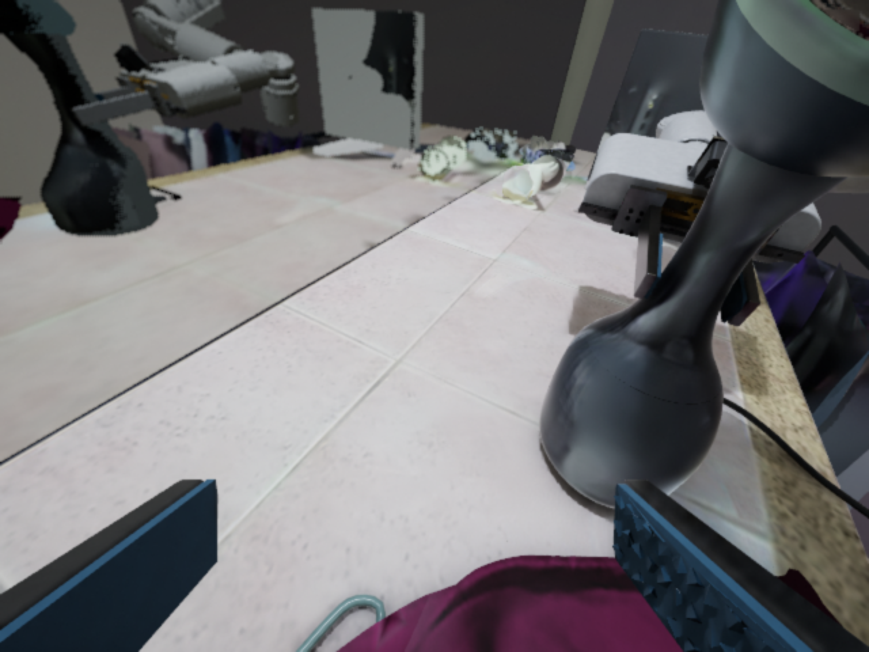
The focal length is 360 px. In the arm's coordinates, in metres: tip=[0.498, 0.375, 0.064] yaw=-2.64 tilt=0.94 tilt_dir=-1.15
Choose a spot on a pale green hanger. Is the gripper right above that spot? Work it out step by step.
Pale green hanger: at (367, 602)
Going straight down, the gripper lands at: (393, 644)
Offset right in the image: about -0.016 m
Offset up in the image: about 0.021 m
Image right, in the arm's axes = (cos(yaw), sin(yaw)) = (cos(-2.64), sin(-2.64)) = (-0.877, -0.481)
Image up, in the arm's axes = (-sin(yaw), cos(yaw)) = (0.481, -0.877)
Move = offset right * image right + offset up * image up = -0.016 * (-0.877, -0.481) + 0.021 * (0.481, -0.877) = (0.024, -0.011) m
Target = tip + move = (0.498, 0.375) + (0.024, -0.011) = (0.522, 0.364) m
Length of the move = sqrt(0.024^2 + (-0.011)^2) = 0.026 m
Lined up (within 0.02 m)? 0.026 >= 0.02, so no
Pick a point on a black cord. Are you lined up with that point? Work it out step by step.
Black cord: at (816, 473)
Going straight down, the gripper lands at: (393, 644)
Offset right in the image: about 0.335 m
Offset up in the image: about 0.116 m
Image right, in the arm's axes = (cos(yaw), sin(yaw)) = (cos(-2.64), sin(-2.64)) = (-0.877, -0.481)
Image up, in the arm's axes = (-sin(yaw), cos(yaw)) = (0.481, -0.877)
Move = offset right * image right + offset up * image up = 0.335 * (-0.877, -0.481) + 0.116 * (0.481, -0.877) = (-0.238, -0.263) m
Target = tip + move = (0.498, 0.375) + (-0.238, -0.263) = (0.260, 0.112) m
Length of the move = sqrt((-0.238)^2 + (-0.263)^2) = 0.355 m
Lined up (within 0.02 m)? 0.355 >= 0.02, so no
